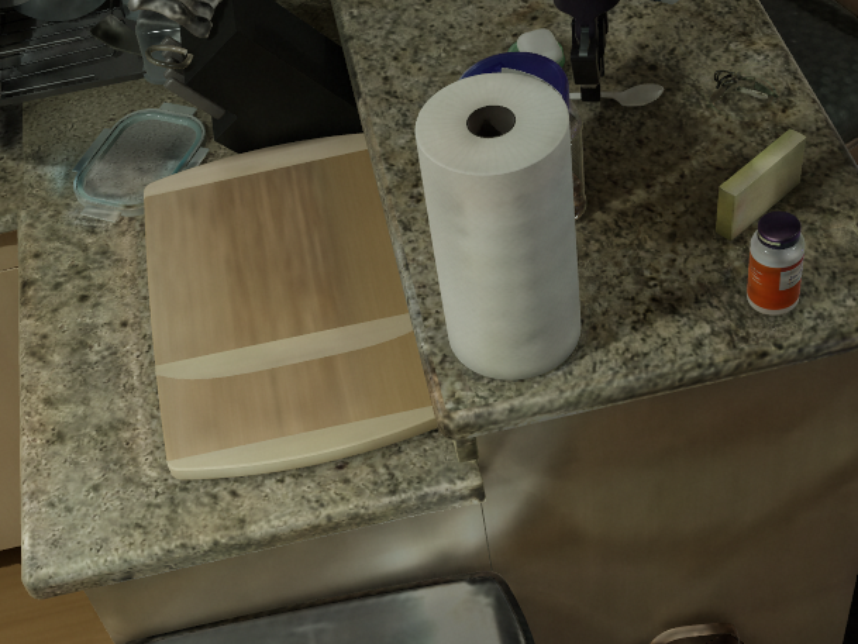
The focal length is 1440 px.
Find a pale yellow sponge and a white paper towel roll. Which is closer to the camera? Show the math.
Pale yellow sponge: pixel (781, 178), depth ≈ 150.4 cm
White paper towel roll: pixel (513, 169), depth ≈ 122.7 cm
Compare the depths: 122.7 < 150.4
Closer: white paper towel roll
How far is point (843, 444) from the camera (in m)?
1.597
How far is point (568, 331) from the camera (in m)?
1.419
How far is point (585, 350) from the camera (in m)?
1.448
